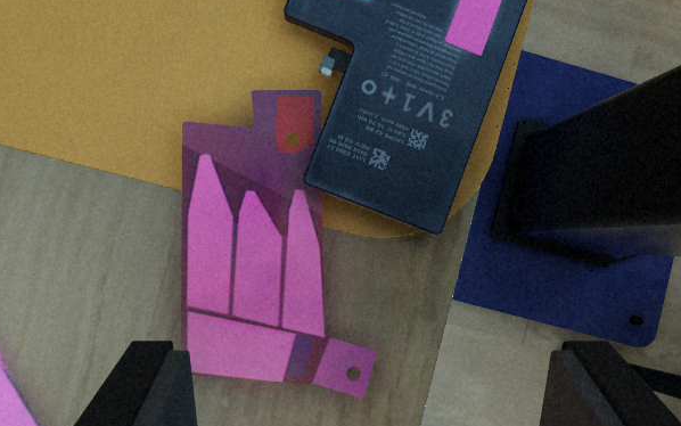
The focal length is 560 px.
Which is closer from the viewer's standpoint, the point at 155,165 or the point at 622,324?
the point at 155,165

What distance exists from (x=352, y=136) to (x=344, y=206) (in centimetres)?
2.1

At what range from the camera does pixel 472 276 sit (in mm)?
888

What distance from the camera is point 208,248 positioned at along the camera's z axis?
0.521 ft

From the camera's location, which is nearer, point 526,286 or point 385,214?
point 385,214

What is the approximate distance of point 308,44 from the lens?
0.551 feet

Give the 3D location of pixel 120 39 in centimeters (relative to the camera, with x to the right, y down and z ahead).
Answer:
(-6.4, -5.1, 16.3)

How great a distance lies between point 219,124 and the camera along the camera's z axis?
6.35 inches

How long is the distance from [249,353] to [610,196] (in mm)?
546

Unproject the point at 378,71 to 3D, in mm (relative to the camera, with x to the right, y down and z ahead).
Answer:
(11, -41, 161)

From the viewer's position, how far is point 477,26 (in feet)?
0.541

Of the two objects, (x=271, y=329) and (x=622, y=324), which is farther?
(x=622, y=324)

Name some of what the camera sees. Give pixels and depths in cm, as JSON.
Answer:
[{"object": "black phone battery", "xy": [449, 55], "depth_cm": 16.4}, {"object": "cut pink sheet", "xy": [227, 244], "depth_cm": 15.9}]

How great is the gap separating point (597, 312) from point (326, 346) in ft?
2.824

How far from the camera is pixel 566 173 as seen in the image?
0.720m

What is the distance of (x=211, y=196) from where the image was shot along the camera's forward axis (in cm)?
16.0

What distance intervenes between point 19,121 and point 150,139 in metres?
0.037

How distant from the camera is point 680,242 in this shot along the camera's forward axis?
0.591 metres
